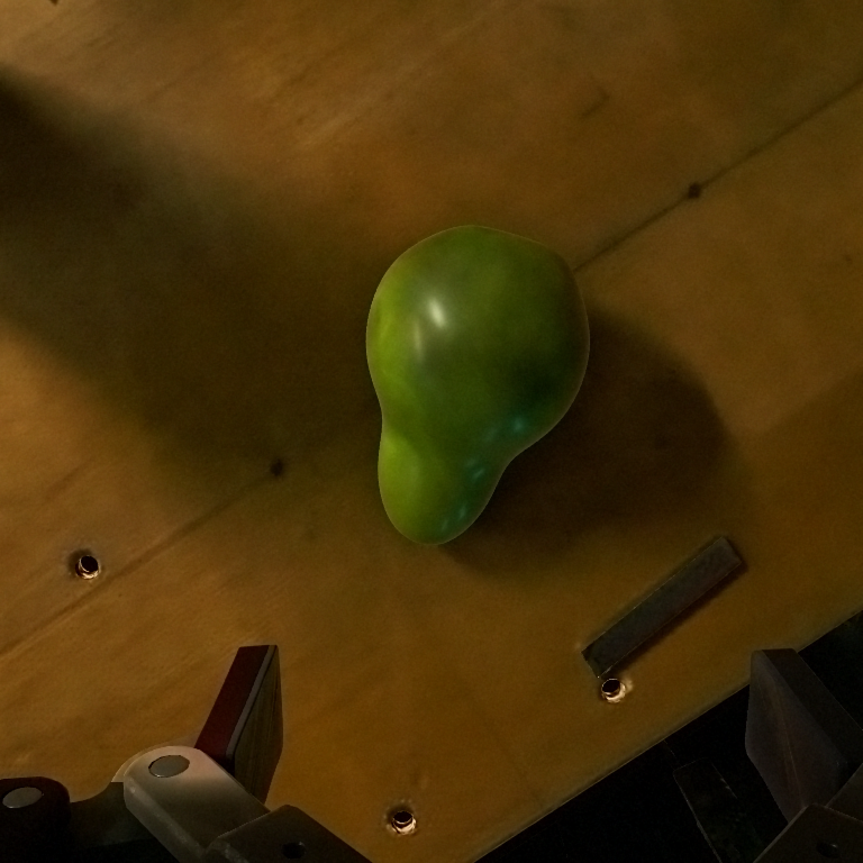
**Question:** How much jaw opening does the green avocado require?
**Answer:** 5.8 cm

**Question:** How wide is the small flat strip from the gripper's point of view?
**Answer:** 1.0 cm

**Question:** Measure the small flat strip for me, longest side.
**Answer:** 5.9 cm

